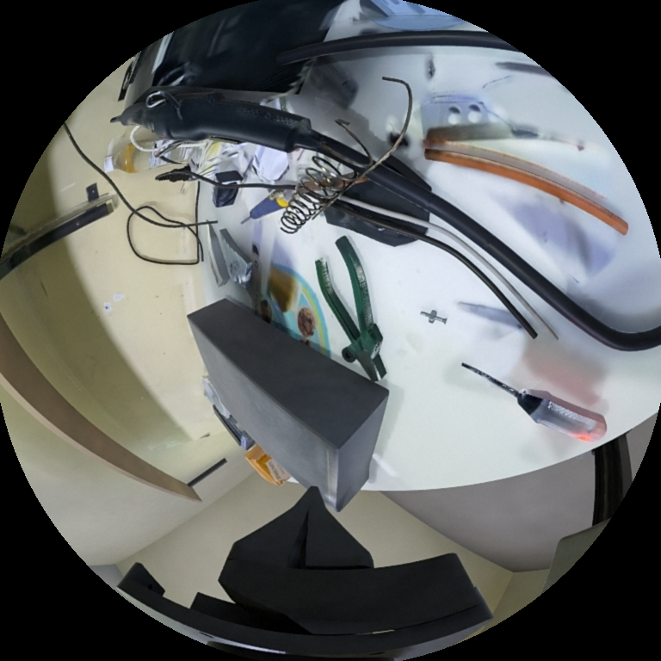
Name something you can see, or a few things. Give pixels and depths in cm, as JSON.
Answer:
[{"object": "green handled pliers", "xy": [368, 331], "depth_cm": 20.9}, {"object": "large dark grey box", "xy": [267, 381], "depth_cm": 23.9}]

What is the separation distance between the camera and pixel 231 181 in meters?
0.240

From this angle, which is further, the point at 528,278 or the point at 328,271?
the point at 328,271

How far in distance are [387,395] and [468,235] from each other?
16.7cm

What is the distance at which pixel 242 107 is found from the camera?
0.291 feet

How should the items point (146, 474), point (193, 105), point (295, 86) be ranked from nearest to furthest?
point (193, 105), point (295, 86), point (146, 474)

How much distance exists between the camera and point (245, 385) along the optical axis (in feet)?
0.866

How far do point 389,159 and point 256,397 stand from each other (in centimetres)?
26.9

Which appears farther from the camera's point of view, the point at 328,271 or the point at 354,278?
the point at 328,271

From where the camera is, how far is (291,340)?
302 millimetres

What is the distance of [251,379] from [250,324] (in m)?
0.120

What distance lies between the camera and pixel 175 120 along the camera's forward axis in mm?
83

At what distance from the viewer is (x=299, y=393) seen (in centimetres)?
22.6

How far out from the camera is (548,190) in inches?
2.89

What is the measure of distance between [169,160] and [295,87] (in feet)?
0.883

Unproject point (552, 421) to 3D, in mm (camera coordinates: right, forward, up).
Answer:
(149, 96, -61)

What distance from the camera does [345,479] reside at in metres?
0.245

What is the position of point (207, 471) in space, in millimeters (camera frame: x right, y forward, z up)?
(-774, 1142, -888)
